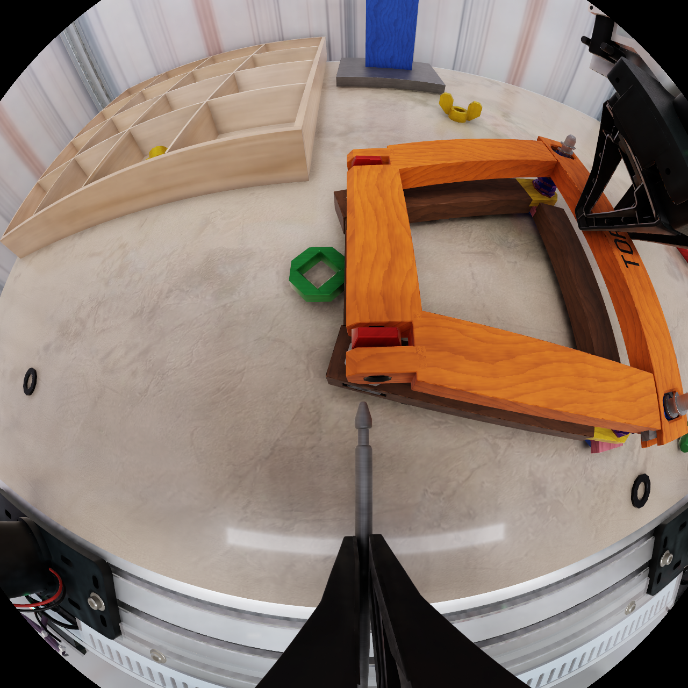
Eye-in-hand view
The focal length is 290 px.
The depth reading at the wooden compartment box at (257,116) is 9.2 inches.
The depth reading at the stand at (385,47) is 10.1 inches.
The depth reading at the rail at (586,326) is 5.3 inches.
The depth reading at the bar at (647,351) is 3.3 inches.
